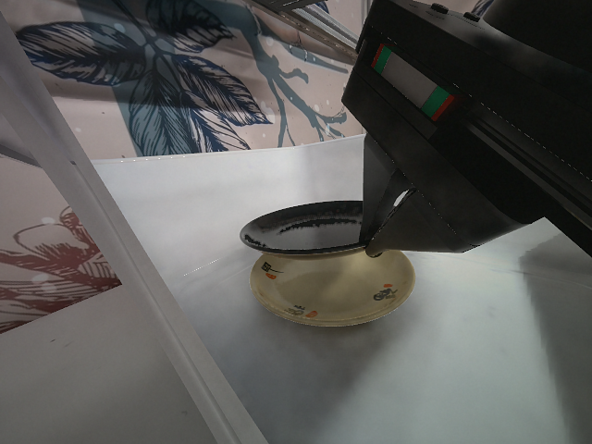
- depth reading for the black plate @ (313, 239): 17 cm
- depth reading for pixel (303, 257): 12 cm
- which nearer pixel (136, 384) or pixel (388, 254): pixel (136, 384)
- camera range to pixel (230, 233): 27 cm
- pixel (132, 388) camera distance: 12 cm
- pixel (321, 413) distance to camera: 9 cm
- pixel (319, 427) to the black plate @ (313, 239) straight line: 12 cm
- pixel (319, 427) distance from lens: 9 cm
